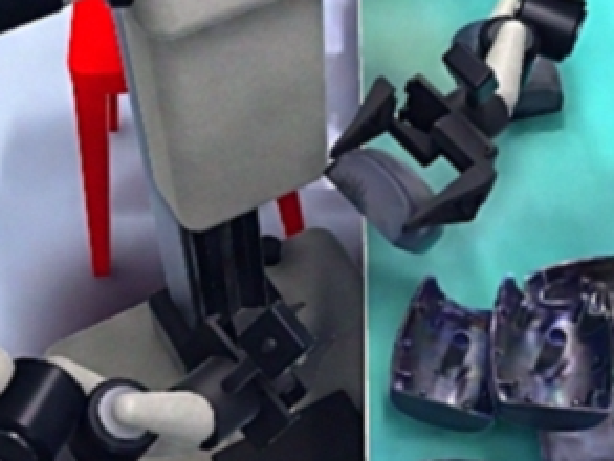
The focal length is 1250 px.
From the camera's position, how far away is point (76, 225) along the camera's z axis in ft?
7.043

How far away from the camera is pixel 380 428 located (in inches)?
42.68

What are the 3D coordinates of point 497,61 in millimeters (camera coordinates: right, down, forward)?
(168, -148, 1088)

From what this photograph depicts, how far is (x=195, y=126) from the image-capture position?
3.744ft

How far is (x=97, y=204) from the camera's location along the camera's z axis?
1.956 metres

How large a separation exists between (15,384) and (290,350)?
190mm

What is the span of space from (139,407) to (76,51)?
3.320 feet

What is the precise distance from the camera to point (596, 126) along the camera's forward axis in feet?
4.275

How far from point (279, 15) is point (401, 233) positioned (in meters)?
0.222

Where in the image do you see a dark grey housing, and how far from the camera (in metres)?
(384, 202), 1.056 metres

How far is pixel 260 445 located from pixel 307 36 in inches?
14.91

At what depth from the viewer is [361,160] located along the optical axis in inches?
42.00

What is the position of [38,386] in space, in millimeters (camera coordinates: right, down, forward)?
(-184, 108, 869)

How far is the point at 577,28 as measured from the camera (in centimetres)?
112.8

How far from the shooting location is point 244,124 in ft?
3.845
